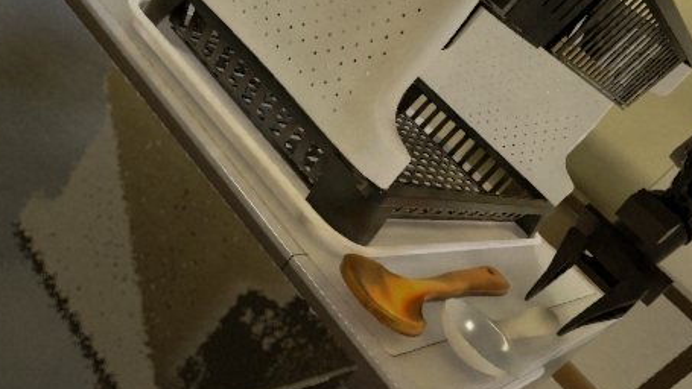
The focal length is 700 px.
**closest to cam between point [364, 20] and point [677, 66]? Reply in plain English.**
The nearer one is point [364, 20].

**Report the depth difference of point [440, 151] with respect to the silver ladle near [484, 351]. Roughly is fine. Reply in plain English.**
It's 42 centimeters farther away.

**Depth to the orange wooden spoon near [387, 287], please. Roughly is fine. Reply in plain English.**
Roughly 48 centimeters from the viewpoint.

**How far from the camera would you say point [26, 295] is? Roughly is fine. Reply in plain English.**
Estimated at 26 centimeters.

